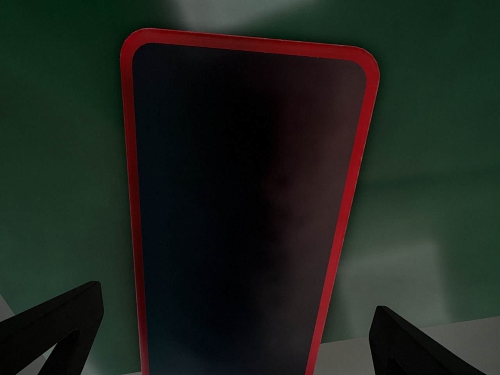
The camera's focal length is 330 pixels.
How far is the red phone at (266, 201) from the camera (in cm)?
12.1
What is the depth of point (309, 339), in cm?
14.8
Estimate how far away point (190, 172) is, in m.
0.12
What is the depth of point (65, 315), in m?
0.09
